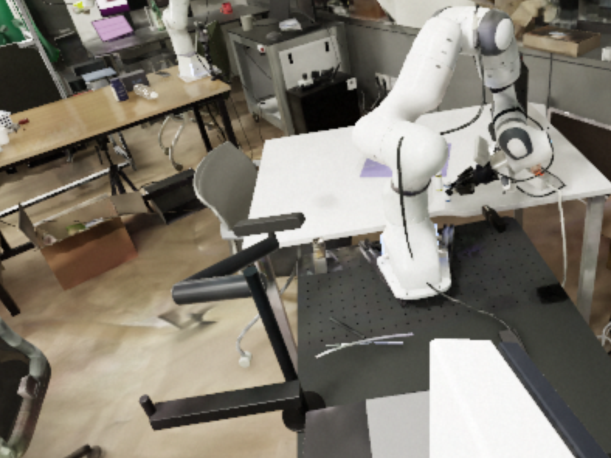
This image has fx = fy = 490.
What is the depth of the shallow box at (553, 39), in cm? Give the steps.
Physical size: about 37.8 cm
Edge pixels: (524, 35), (598, 47)
Size in the image = sqrt((598 - 524)^2 + (47 - 35)^2) = 75 px
Distance = focal length * physical size / size in the image = 490 * 37.8 / 75 = 247.0 cm
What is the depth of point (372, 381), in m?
1.037
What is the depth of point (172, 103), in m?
2.659
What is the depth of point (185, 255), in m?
2.849
